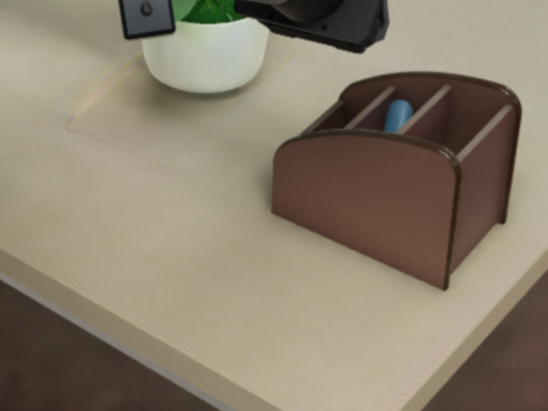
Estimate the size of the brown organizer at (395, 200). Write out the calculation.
True size ≈ 16.3 cm
Edge pixels: (318, 117), (508, 203)
Size in pixels = √((508 − 318)² + (203 − 117)²) = 209 px
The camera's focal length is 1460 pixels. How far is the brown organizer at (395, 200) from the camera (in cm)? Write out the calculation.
Distance from the camera = focal length × true size / size in pixels = 1460 × 16.3 / 209 = 113.9 cm
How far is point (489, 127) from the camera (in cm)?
107.1
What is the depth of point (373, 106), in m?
1.134
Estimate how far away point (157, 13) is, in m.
1.156
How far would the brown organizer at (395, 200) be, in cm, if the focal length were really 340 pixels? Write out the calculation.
Distance from the camera = focal length × true size / size in pixels = 340 × 16.3 / 209 = 26.5 cm
